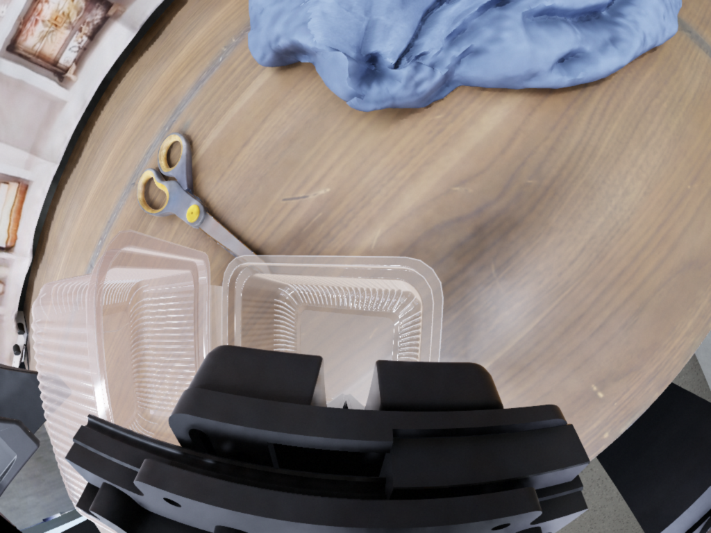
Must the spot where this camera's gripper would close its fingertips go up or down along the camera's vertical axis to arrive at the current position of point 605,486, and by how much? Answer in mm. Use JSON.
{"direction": "down", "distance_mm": 788}

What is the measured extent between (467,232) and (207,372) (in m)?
0.170

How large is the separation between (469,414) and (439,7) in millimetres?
226

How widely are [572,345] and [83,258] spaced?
55.0 cm

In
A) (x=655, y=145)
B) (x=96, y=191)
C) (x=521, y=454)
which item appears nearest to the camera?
(x=521, y=454)

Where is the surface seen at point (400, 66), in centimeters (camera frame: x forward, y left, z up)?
(16.0, -2.6, 11.7)

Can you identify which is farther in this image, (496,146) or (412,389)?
(496,146)

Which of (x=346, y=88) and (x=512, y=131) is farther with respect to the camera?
(x=512, y=131)

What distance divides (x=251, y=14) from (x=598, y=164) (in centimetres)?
28.3

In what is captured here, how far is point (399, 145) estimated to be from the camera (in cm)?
19.9

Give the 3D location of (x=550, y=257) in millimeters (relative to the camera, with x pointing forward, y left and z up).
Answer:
(166, -117, 5)

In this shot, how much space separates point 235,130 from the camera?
0.807 feet

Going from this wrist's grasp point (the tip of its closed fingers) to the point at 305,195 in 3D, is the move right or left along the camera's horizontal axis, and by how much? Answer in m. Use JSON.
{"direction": "left", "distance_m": 0.030}

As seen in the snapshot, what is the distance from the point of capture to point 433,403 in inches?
1.65

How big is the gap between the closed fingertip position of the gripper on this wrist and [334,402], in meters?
0.038

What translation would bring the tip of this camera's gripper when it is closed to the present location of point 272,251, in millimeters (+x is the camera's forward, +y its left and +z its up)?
(73, 55, 79)

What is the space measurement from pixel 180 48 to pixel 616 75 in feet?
1.494

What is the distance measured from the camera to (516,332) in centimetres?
17.1

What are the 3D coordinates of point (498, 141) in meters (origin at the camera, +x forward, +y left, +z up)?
(0.178, -0.091, 0.079)

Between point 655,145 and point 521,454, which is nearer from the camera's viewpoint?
point 521,454

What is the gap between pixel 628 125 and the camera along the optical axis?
146 millimetres

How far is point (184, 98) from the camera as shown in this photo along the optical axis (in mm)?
276

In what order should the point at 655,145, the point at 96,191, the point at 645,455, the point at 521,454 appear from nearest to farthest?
the point at 521,454 → the point at 655,145 → the point at 645,455 → the point at 96,191

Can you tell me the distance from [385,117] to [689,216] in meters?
0.232

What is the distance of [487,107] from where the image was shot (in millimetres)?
180

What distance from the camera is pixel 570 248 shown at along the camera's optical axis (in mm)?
162

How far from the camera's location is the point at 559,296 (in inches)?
6.41
